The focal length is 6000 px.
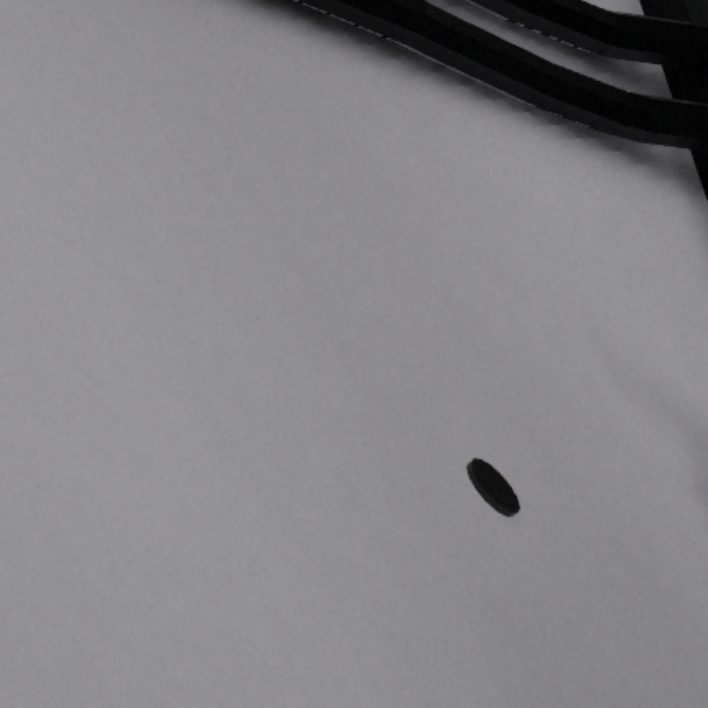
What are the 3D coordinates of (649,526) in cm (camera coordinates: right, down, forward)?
(2.6, 1.5, 53.7)

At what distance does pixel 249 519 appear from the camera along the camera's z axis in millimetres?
468

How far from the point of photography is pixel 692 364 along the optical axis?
577 millimetres

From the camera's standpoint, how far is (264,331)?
497mm

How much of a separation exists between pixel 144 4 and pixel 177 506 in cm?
8.1

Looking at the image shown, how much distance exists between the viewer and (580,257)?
0.573m

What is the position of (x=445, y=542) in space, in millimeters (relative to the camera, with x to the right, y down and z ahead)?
(8, 16, 496)

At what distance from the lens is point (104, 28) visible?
516 millimetres

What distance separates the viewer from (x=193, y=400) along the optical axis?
475mm

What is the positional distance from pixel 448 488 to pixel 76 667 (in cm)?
8.5

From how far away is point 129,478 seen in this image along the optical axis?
1.494ft

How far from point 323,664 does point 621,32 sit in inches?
6.63

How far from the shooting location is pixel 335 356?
0.506 m

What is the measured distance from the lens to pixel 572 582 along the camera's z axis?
0.513 meters

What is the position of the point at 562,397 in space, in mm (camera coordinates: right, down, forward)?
(19, 4, 542)

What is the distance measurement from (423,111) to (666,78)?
2.87 inches
